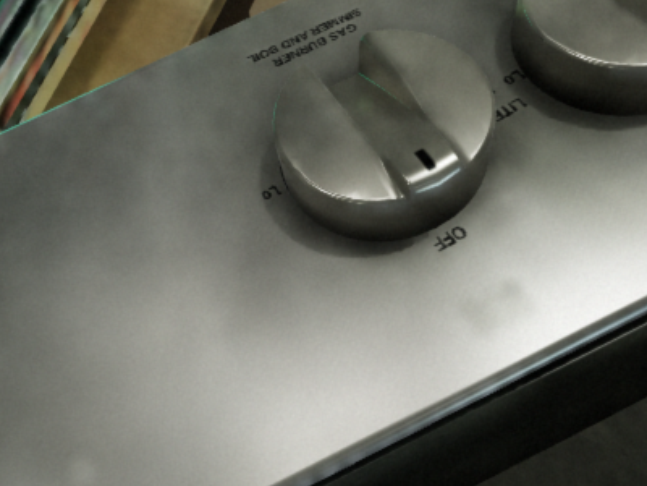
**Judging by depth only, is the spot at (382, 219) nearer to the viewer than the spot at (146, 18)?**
Yes.

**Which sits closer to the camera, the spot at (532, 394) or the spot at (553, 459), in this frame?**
spot at (553, 459)

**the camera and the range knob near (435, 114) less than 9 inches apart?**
Yes.

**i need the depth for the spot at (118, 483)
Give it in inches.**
4.9

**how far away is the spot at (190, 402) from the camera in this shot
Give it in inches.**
5.2

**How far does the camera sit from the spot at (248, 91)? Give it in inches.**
6.9

